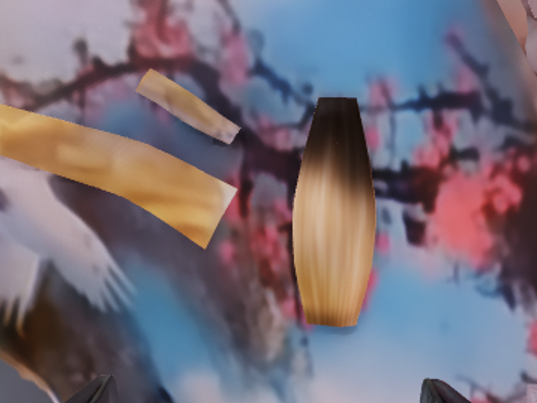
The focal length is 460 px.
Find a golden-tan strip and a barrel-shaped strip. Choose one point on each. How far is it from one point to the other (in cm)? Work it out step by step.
Golden-tan strip: at (206, 197), depth ~ 18.8 cm
Barrel-shaped strip: at (330, 192), depth ~ 18.4 cm
Offset in the image plane ~ 5.0 cm
Depth offset = 18.8 - 18.4 = 0.4 cm
Distance = sqrt(offset in the image plane**2 + depth offset**2) = sqrt(5.0**2 + 0.4**2) = 5.0 cm
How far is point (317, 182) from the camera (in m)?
0.18
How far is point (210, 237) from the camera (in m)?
0.19
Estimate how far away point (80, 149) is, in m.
0.19
